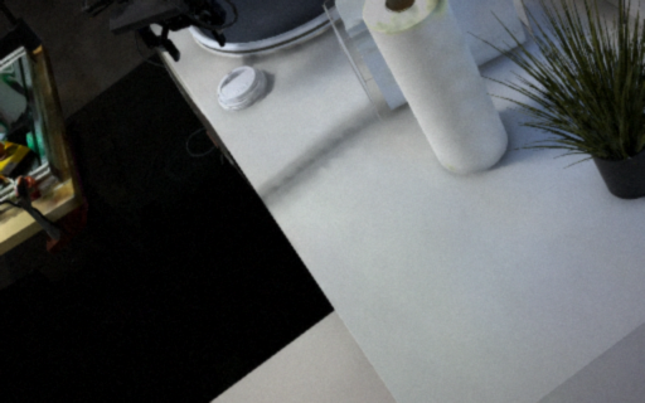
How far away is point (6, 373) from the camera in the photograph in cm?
236.8

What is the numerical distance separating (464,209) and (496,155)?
0.089 m

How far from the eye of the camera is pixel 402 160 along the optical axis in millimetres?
1388

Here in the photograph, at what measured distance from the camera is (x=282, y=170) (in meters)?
1.489

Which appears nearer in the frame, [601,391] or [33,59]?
[601,391]

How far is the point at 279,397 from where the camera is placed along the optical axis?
1.230 metres

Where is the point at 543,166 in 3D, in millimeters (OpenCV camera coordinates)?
(295, -46, 1266)

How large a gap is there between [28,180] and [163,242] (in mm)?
775

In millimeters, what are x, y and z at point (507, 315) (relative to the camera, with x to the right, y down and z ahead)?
(224, 139, 1152)

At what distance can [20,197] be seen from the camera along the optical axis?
69.65 inches

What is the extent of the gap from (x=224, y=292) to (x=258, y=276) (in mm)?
107

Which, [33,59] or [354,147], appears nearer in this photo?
[354,147]

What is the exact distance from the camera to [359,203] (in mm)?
1374

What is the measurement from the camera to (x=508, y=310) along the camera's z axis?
1156mm

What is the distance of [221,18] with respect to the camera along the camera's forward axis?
157.7cm

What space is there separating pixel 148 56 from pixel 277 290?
1.374 m

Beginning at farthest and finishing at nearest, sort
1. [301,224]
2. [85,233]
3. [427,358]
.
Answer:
[85,233] → [301,224] → [427,358]
